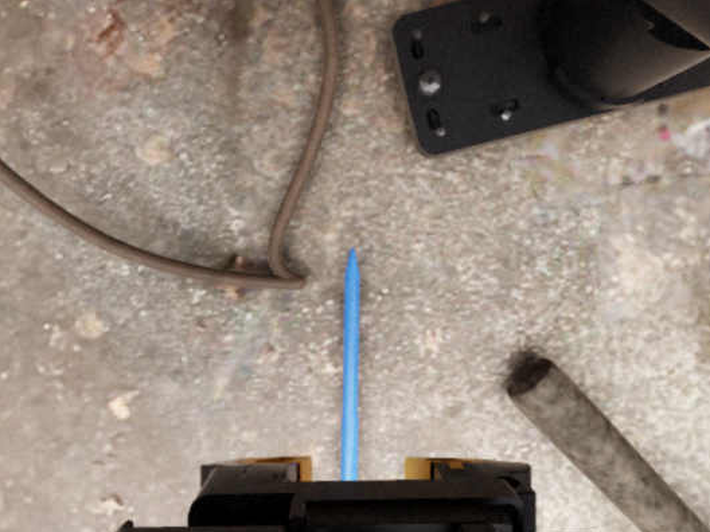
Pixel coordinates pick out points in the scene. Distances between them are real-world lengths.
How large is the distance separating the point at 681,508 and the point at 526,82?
22.6 cm

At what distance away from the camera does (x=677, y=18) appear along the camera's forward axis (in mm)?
127

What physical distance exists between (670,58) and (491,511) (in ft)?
0.572

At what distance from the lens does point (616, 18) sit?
0.166 metres

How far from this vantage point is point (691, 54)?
164 millimetres

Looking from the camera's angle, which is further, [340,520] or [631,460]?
[631,460]

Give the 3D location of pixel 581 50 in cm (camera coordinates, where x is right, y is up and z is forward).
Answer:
(9.6, 9.2, 19.1)

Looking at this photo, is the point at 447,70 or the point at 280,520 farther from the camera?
the point at 447,70

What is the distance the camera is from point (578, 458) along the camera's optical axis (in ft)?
0.734

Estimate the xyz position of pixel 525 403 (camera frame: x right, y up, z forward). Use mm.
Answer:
(85, -69, 222)

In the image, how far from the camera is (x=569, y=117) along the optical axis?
21.9 centimetres

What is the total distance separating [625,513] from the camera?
9.07 inches

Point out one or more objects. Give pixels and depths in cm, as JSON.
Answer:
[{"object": "blue pen", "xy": [348, 380], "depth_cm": 23.3}, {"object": "brown cord", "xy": [6, 176], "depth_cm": 19.8}]

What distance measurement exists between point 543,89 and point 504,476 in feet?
0.599

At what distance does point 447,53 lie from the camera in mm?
215

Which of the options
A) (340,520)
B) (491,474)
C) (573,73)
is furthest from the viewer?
(573,73)

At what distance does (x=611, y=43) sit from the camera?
17.5cm

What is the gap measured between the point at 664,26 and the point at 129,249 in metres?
0.239
